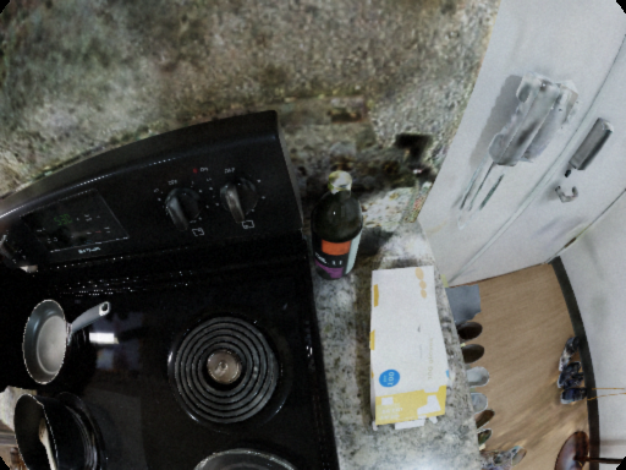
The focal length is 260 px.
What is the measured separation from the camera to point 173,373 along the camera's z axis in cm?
39.0

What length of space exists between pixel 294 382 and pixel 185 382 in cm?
19.3

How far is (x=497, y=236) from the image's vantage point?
84.9cm

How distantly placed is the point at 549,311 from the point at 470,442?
5.080 feet

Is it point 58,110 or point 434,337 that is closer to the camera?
point 58,110

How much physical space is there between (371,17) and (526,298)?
5.954ft

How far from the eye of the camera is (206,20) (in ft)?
0.636

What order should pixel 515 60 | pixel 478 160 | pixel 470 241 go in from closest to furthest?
pixel 515 60, pixel 478 160, pixel 470 241

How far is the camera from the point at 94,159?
0.270 metres

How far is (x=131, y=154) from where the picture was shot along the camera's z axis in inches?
10.29

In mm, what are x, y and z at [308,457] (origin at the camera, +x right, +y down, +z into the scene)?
(-7, 359, 321)

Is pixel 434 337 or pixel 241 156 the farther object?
pixel 434 337

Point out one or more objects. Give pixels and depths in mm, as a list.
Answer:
- bottle (341, 227): 381 mm
- stove burner coil (221, 370): 389 mm
- stove knob (239, 190): 289 mm
- white door (580, 195): 659 mm
- grey pan (48, 350): 368 mm

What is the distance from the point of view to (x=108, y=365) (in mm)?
391

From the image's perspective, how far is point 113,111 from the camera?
25.6cm

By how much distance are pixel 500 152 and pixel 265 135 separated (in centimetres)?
42.3

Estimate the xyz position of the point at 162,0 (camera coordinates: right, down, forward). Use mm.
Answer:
(-153, -237, 160)

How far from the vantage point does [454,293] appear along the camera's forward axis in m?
0.752
